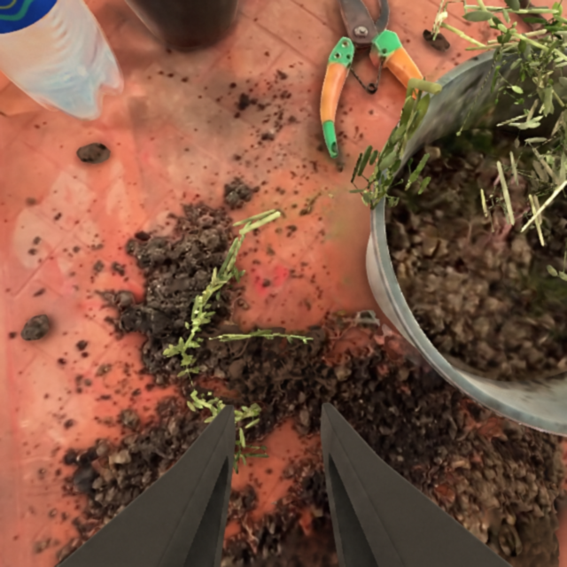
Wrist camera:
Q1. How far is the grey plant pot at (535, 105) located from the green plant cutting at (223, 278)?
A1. 22.5 centimeters

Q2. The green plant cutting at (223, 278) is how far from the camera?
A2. 23.3 centimeters

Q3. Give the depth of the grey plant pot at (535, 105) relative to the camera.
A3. 15.6 centimeters

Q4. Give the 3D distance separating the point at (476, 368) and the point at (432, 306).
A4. 5.1 centimeters

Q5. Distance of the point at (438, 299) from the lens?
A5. 19.3 centimeters

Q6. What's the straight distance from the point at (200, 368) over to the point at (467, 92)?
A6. 27.7 centimeters

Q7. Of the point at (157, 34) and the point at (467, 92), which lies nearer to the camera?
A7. The point at (467, 92)

